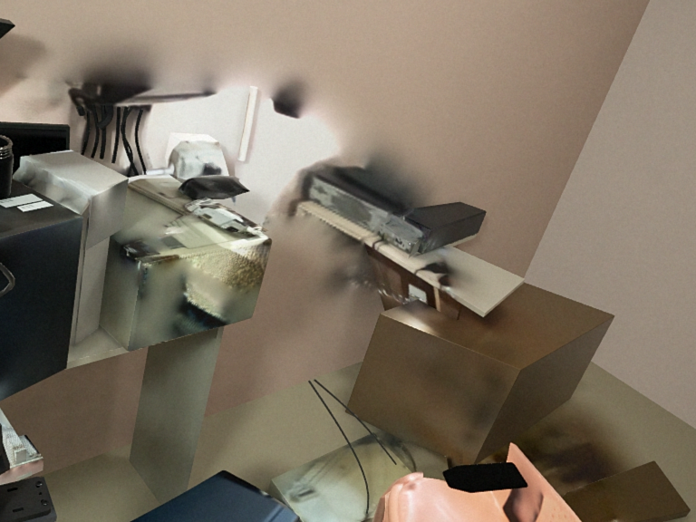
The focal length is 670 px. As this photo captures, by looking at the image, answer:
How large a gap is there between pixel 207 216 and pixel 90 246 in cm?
29.8

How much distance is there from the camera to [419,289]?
256.8cm

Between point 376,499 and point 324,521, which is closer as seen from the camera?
point 324,521

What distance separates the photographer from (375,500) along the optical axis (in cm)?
220.9

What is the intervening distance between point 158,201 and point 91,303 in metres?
0.30

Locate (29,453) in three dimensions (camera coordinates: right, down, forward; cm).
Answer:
(-56.4, 34.1, 115.7)

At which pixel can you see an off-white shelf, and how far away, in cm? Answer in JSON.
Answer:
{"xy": [479, 291], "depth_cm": 242.4}

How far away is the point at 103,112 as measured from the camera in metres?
1.52

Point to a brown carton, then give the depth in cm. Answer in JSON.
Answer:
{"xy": [486, 360], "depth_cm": 240.6}

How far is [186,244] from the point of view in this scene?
136.6 centimetres

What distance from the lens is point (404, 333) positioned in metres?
2.46

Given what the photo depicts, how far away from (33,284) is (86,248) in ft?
0.53

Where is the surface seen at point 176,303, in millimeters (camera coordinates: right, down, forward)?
(-357, 88, 1373)

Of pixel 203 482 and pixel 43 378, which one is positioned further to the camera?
pixel 203 482

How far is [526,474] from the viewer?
1.75 meters

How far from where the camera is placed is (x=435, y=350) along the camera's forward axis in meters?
2.45

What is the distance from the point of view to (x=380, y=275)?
2.69 metres

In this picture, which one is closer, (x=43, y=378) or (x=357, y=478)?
(x=43, y=378)

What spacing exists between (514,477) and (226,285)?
2.872ft
